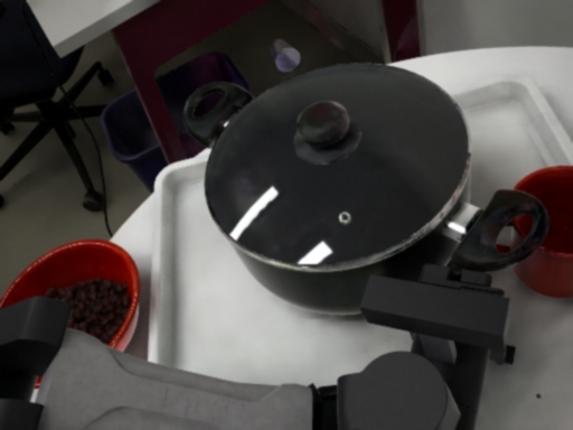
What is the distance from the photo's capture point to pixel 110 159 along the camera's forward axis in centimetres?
195.8

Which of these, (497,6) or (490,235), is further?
(497,6)

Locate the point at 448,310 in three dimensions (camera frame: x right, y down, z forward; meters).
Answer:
(0.101, 0.060, 0.357)

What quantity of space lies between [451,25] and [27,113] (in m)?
1.459

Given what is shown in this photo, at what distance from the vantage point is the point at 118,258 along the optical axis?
1.979 ft

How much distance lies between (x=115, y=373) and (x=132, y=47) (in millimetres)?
875

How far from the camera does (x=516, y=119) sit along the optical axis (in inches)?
24.99

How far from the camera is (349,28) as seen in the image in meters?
1.859

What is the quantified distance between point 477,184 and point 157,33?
74.9 centimetres

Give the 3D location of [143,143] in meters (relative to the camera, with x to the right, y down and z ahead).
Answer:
(-0.409, -0.204, 1.634)

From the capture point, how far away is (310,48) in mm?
2043

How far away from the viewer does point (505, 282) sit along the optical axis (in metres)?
0.524

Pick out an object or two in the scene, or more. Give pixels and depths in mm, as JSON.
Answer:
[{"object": "cookware", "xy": [332, 178], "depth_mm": 480}, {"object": "dark beans", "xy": [115, 289], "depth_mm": 619}, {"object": "black pot", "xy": [461, 232], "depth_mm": 454}, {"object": "red bowl", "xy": [65, 265], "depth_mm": 628}]

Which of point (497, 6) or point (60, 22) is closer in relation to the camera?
point (60, 22)

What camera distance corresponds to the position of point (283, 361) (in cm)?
53.3

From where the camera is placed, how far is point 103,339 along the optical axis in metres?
0.579

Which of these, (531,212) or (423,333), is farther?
(531,212)

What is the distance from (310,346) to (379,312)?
176mm
